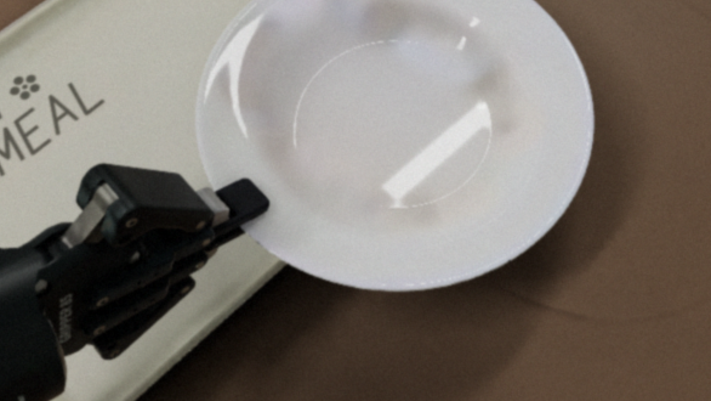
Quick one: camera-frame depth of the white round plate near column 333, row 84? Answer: Around 451 mm.
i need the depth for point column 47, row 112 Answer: Around 517 mm.
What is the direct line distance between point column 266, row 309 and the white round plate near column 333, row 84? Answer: Around 143 mm.
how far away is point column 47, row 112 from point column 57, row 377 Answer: Around 264 mm.
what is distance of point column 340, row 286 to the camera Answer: Around 456 mm.
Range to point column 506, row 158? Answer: Around 420 mm.
